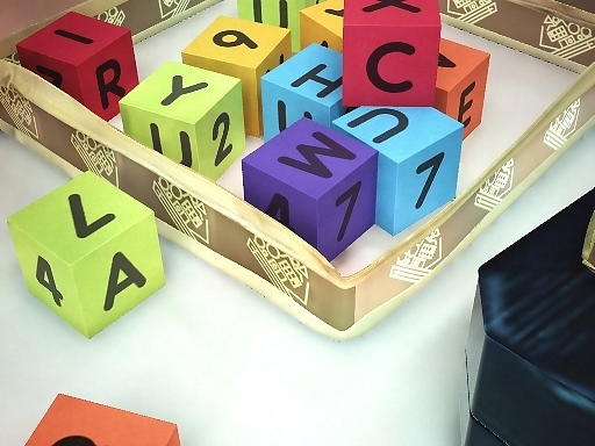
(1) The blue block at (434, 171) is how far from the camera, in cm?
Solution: 47.2 cm.
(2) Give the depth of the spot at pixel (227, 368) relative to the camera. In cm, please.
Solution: 41.4 cm.
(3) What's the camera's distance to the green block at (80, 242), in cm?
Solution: 40.8 cm.
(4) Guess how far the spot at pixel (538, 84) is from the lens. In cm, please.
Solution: 59.0 cm.
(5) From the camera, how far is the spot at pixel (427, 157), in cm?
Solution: 46.1 cm.
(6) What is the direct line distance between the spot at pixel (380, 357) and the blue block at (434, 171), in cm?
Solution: 11.1 cm.
